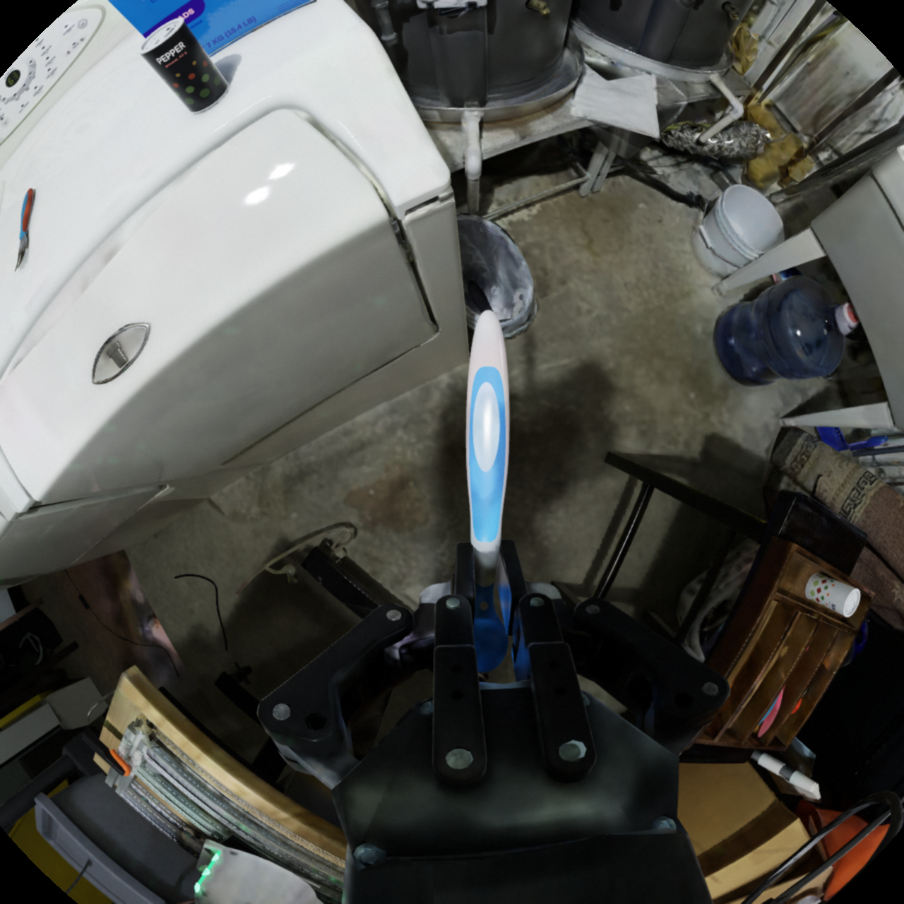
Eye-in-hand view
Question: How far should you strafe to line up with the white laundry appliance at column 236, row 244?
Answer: left: 7.5 in

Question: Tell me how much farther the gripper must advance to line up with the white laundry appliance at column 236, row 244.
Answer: approximately 6.7 in

